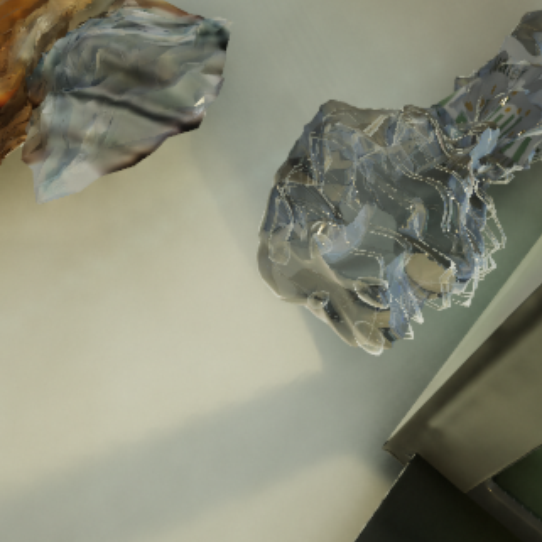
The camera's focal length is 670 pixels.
(1) Which is at a greater distance from the camera, the crumpled snack bag @ column 130, row 75 or the spot at pixel column 453, row 451?
Solution: That's the crumpled snack bag @ column 130, row 75.
(2) What's the camera's distance to the spot at pixel column 206, row 451?
Solution: Roughly 22.0 centimetres.
(3) how far away is the crumpled plastic bottle @ column 340, row 216 from the camera in this shot
Solution: Somewhere near 21.1 centimetres.
(4) The crumpled plastic bottle @ column 340, row 216 to the crumpled snack bag @ column 130, row 75, how far?
Solution: About 8.2 centimetres apart.
(5) Now find how far the spot at pixel column 7, row 429 is from the spot at pixel column 178, row 382.
Solution: Estimated: 5.7 centimetres.
(6) Can you tell how far the spot at pixel column 83, row 453 is from the camera?
Solution: 21.5 centimetres.
(7) the camera and the spot at pixel column 7, row 429 less than 9.6 centimetres apart? Reply YES or NO.
Solution: NO
